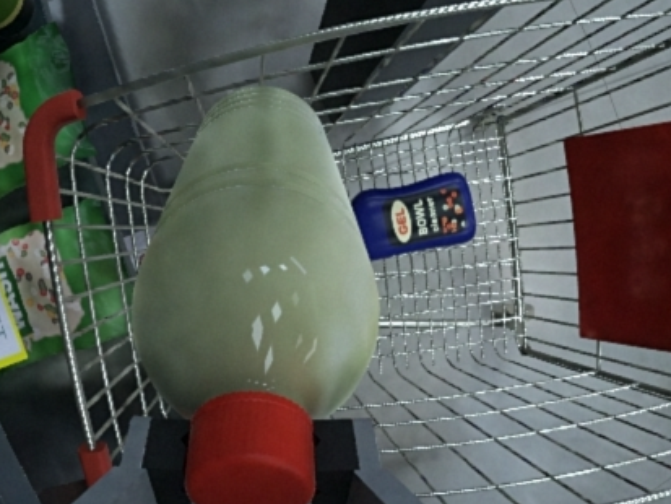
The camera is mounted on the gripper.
the pale green liquid bottle at pixel [272, 290] depth value: 5in
the spot at [36, 184] distance from lens: 12in
extra camera distance the spot at [502, 465] compared to the spot at [39, 405]: 25in
viewer distance to the silver wire shopping cart at pixel [639, 218]: 19in
distance the silver wire shopping cart at pixel [639, 218] to the pale green liquid bottle at pixel [272, 290]: 20in
the spot at [527, 108] camera range: 25in
depth reading for the spot at [187, 34]: 40in
